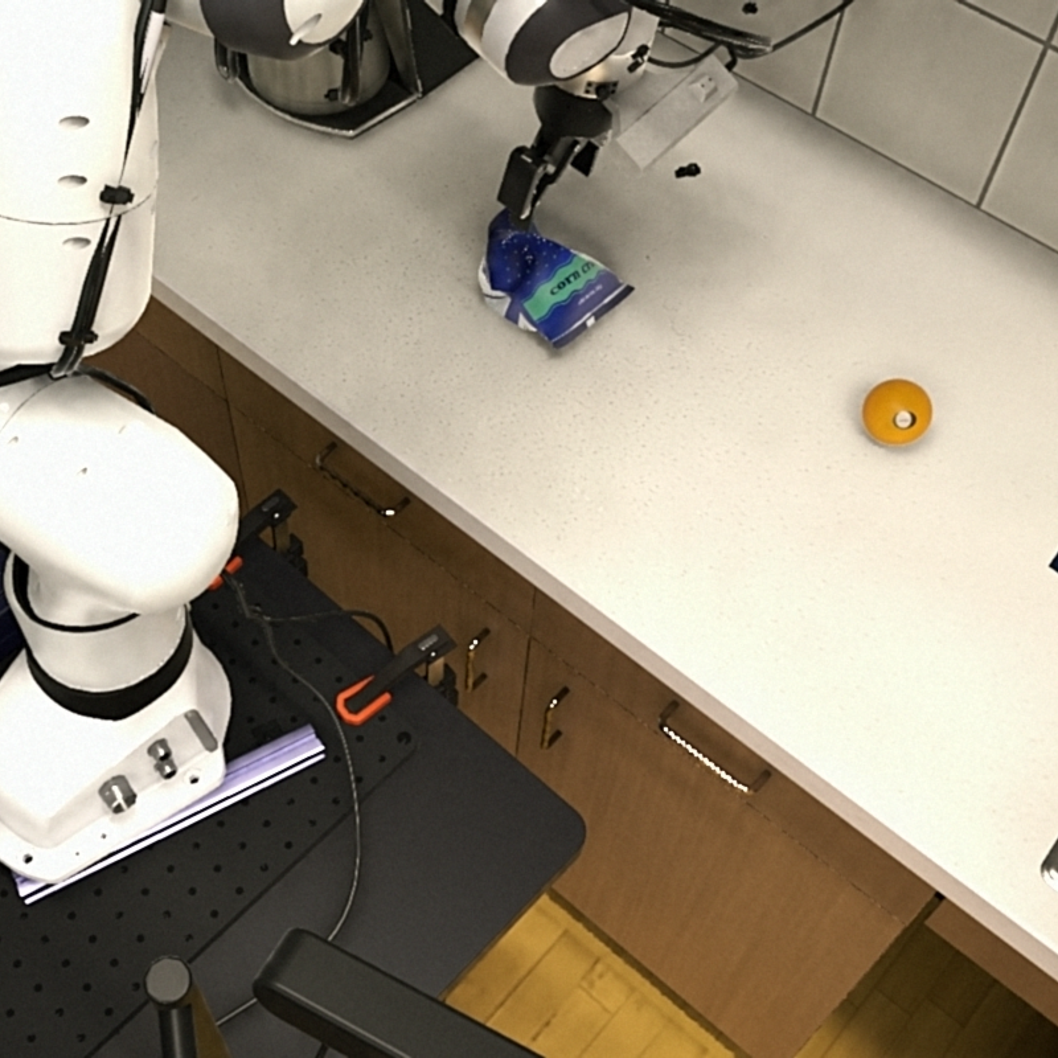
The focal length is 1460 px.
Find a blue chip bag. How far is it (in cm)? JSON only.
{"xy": [517, 271], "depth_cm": 138.0}
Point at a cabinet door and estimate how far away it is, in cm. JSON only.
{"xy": [694, 902], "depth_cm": 159.6}
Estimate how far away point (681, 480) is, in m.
1.31
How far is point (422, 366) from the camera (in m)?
1.38
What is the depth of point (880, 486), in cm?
130.3
